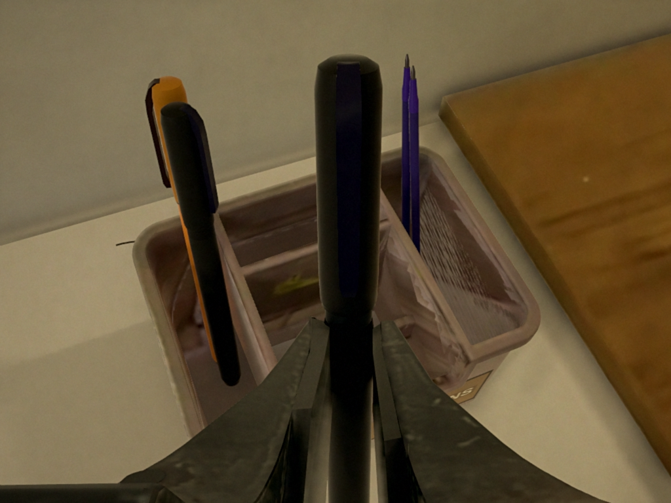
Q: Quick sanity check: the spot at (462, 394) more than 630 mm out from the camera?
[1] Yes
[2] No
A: [2] No
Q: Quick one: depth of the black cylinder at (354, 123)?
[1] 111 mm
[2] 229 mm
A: [1] 111 mm
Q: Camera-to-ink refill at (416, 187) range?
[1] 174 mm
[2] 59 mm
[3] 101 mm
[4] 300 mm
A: [4] 300 mm
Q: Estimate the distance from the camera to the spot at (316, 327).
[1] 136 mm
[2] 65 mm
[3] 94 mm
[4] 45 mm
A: [1] 136 mm
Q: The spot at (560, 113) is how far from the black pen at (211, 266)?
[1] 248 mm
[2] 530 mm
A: [1] 248 mm
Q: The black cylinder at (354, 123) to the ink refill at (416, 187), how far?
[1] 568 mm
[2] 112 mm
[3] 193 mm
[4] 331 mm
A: [3] 193 mm
